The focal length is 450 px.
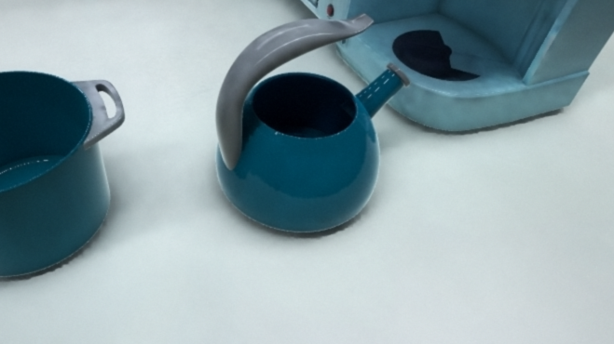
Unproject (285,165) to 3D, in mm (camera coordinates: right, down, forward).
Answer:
(-14, -4, 277)

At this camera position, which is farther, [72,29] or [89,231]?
[72,29]

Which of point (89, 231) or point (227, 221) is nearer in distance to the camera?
point (89, 231)

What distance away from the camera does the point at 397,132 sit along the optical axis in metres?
0.402

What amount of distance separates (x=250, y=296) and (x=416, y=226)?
0.426 ft

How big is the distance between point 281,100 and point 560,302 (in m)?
0.233

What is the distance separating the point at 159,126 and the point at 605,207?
1.154 ft

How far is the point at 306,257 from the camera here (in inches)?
11.88

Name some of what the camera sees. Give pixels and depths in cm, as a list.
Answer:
- teal kettle (300, 152): 27.6 cm

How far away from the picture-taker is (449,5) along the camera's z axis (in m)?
0.461

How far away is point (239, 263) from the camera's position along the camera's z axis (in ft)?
0.956

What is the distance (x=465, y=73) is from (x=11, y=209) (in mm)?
353

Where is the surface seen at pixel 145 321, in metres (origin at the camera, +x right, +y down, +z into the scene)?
(-0.094, 0.087, 0.256)

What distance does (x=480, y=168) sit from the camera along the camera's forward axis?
382 millimetres

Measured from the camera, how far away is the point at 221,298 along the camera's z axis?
273 millimetres

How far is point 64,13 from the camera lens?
0.487 m

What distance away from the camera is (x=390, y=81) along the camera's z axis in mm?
323

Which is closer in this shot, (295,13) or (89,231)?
(89,231)
